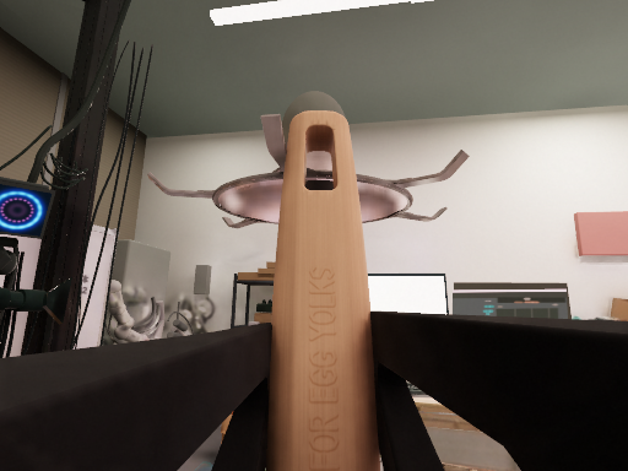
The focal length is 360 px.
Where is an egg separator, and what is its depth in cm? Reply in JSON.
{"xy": [314, 378], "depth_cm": 7.1}
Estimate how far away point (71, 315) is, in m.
1.023
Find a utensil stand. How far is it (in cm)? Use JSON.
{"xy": [252, 195], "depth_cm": 15.8}
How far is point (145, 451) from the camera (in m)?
0.025
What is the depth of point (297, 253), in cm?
8.2
